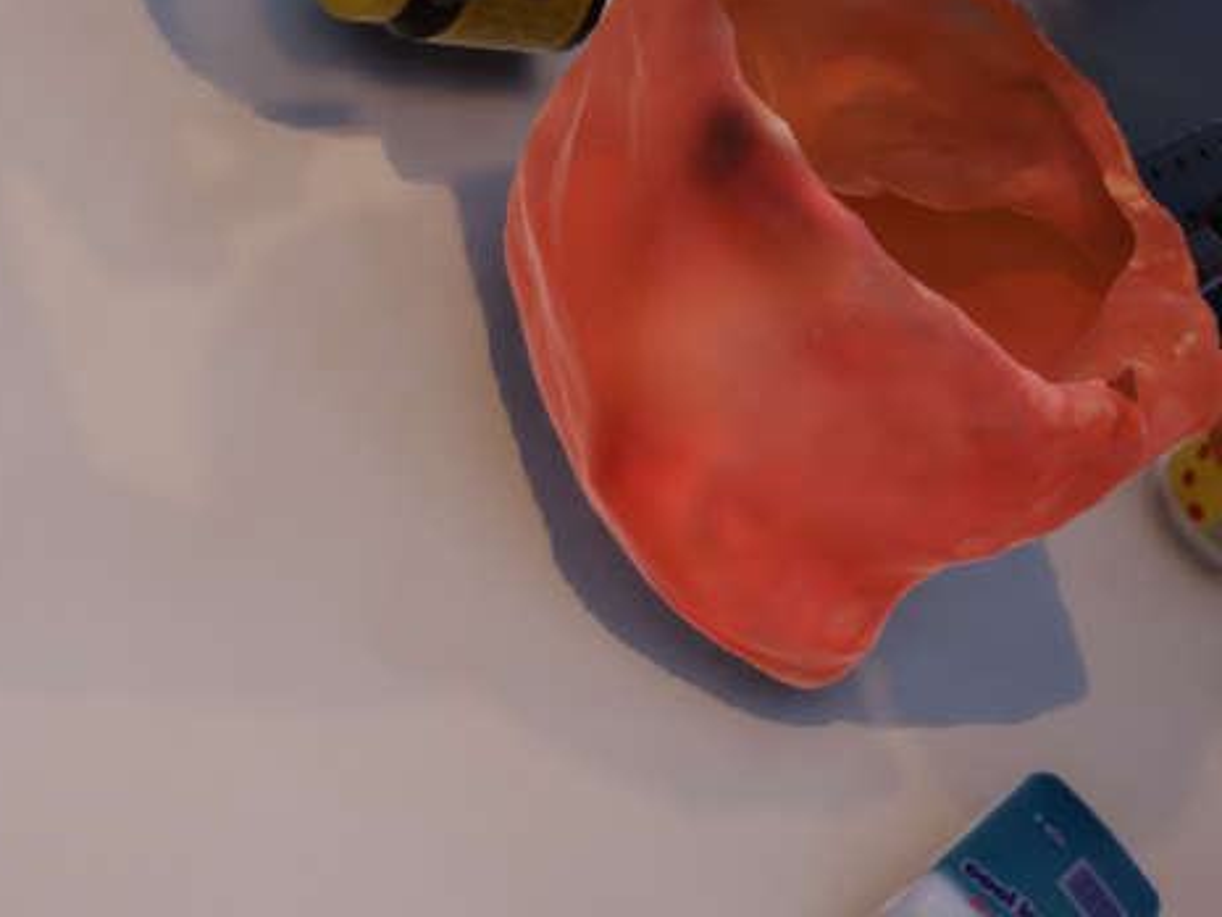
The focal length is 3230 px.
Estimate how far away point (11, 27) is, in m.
1.021
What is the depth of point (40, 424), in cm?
91.7
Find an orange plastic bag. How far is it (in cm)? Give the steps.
Location: (810, 148)
Edge pixels: (544, 403), (1064, 57)
Size in the image = √((1064 - 544)² + (403 - 57)²) = 625 px
Actual size ≈ 21.0 cm
Depth = focal length · actual size / size in the image = 3230 · 21.0 / 625 = 108.5 cm
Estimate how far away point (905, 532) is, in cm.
96.7
